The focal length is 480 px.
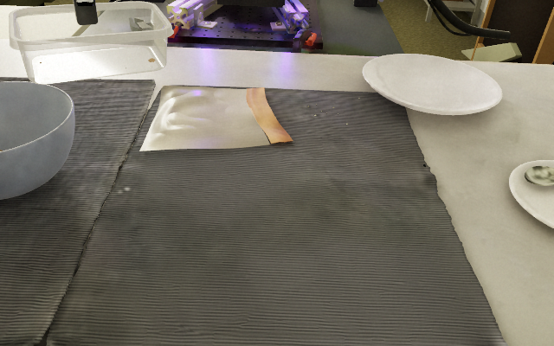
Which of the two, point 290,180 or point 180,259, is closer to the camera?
point 180,259

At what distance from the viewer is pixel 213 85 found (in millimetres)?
701

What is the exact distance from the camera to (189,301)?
37.6cm

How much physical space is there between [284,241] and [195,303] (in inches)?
3.98

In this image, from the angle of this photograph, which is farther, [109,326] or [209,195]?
[209,195]

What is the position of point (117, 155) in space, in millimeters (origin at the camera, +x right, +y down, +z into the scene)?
(-179, -20, 538)

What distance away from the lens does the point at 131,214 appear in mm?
458

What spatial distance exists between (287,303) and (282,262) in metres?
0.044

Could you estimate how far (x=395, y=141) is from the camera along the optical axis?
0.589 m

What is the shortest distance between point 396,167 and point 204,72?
1.137 ft

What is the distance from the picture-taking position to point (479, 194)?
51.2cm

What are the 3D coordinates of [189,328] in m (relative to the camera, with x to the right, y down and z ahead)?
(-0.065, 0.115, 0.356)

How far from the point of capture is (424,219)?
47.0 centimetres

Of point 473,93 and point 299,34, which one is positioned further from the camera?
point 299,34

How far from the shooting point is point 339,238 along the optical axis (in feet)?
1.453

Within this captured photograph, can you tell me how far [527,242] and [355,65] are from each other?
424 millimetres

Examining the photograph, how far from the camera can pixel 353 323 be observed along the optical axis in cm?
36.6
